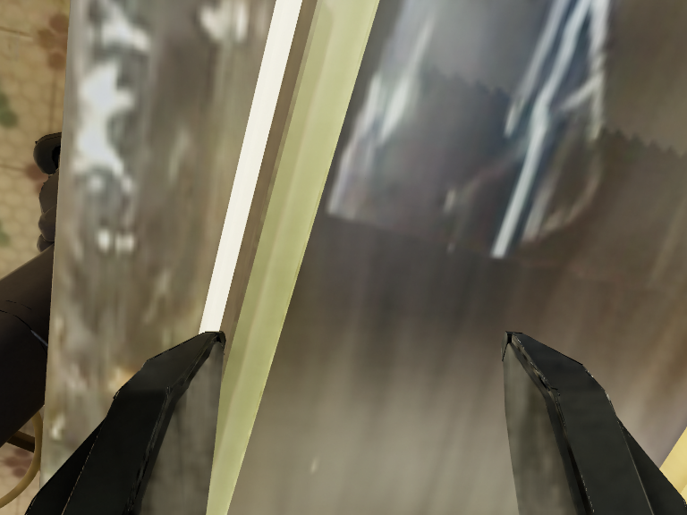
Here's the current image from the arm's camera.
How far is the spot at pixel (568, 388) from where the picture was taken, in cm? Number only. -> 9
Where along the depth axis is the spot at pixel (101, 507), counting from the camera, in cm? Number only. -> 8
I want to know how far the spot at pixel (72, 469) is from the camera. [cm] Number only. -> 9
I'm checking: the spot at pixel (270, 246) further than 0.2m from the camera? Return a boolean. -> False
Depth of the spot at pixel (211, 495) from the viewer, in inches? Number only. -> 7
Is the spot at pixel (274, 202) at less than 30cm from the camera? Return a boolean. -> True
